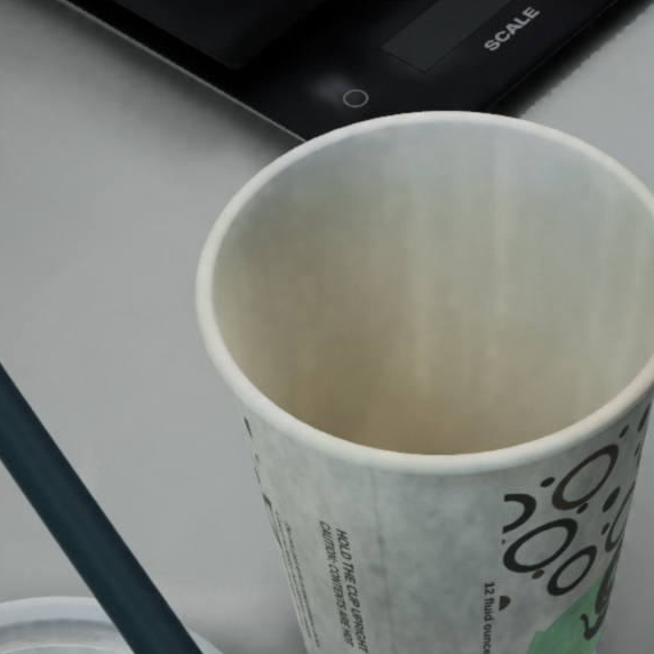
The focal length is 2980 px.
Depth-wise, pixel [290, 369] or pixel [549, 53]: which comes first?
pixel [290, 369]
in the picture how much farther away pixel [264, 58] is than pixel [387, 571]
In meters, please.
0.186
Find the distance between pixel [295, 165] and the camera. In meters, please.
0.557
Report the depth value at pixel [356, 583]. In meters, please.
0.547
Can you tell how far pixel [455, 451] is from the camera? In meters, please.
0.617
